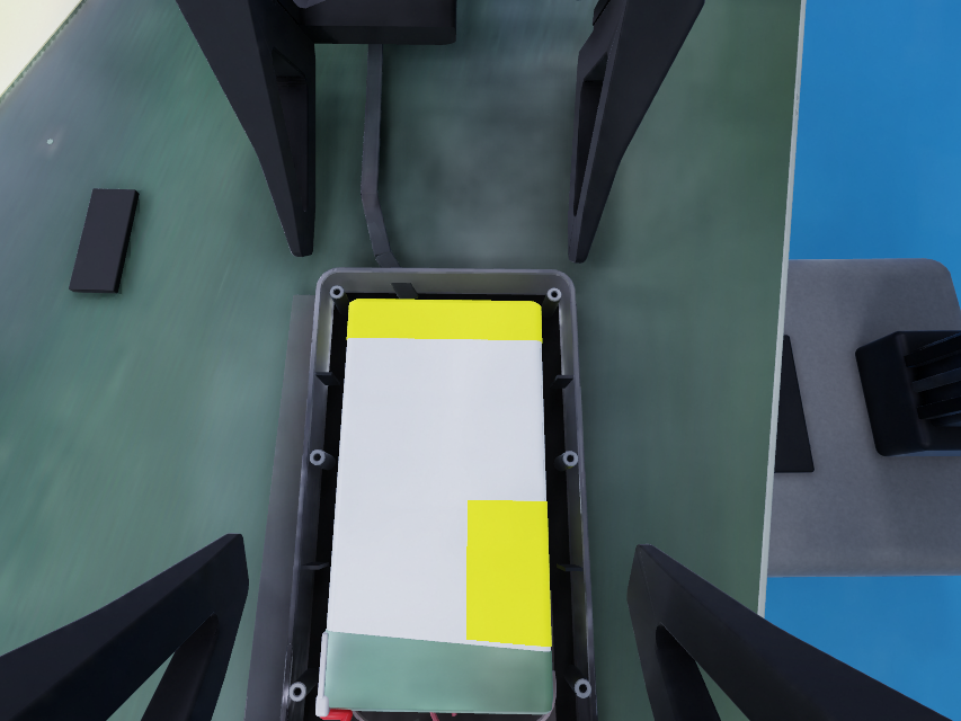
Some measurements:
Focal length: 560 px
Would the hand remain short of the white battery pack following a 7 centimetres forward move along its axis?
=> No
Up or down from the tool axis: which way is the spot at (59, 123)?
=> up
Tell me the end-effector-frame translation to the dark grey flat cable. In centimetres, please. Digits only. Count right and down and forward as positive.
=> (-1.9, -4.1, 9.3)
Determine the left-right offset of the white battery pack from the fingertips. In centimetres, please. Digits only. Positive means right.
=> 0.8
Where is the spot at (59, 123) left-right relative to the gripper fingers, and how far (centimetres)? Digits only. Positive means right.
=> -14.9
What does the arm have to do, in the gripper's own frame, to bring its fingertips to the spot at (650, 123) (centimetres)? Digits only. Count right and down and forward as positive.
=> (7.9, -8.2, 14.4)
